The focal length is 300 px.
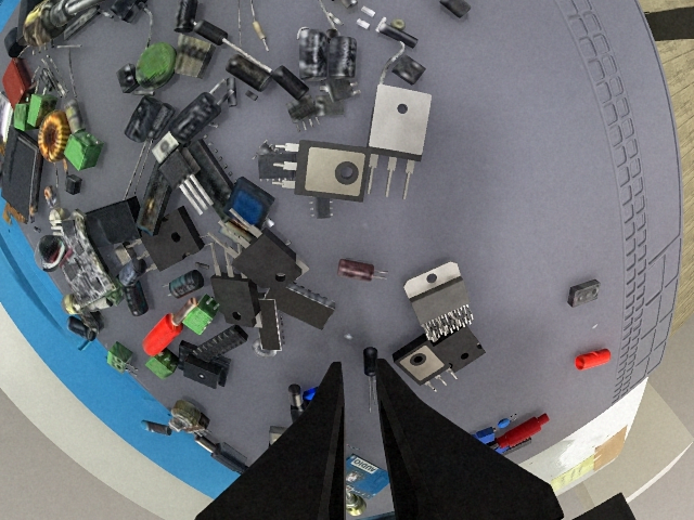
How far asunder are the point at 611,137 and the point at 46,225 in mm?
245

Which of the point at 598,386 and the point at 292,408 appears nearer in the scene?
the point at 292,408

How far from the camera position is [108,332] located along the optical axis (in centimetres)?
11.2

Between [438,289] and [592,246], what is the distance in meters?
0.076

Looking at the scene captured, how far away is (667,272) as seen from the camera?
0.365ft

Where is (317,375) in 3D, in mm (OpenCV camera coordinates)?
(-13, 49, 121)

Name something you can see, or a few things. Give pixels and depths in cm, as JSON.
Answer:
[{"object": "green terminal block", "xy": [87, 145], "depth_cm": 7.0}, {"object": "capacitor", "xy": [370, 363], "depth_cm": 11.1}, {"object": "ic chip", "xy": [305, 304], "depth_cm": 10.1}, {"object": "power transistor", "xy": [395, 144], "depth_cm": 8.0}]

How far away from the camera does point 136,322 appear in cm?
10.9

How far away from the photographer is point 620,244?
0.332 ft

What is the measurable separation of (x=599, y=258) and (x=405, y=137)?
105 millimetres

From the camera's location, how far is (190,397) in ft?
0.420

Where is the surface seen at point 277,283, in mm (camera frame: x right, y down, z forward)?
(-23, 8, 96)

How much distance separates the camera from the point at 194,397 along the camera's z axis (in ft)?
0.420

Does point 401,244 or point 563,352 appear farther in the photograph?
point 563,352

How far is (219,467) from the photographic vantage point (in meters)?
0.165

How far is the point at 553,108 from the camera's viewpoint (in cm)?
7.9

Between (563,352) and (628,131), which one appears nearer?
(628,131)

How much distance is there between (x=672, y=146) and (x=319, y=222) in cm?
18.0
